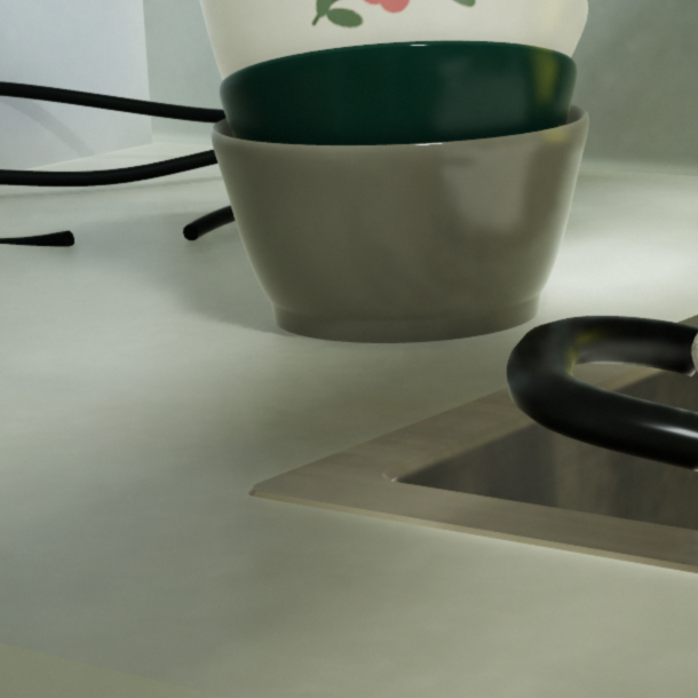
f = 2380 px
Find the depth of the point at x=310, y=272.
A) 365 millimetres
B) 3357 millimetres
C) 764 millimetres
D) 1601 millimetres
C) 764 millimetres
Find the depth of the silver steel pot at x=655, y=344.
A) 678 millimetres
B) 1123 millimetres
A) 678 millimetres
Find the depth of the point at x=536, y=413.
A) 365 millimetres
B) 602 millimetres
B) 602 millimetres
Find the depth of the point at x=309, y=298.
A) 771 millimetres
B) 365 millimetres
A) 771 millimetres
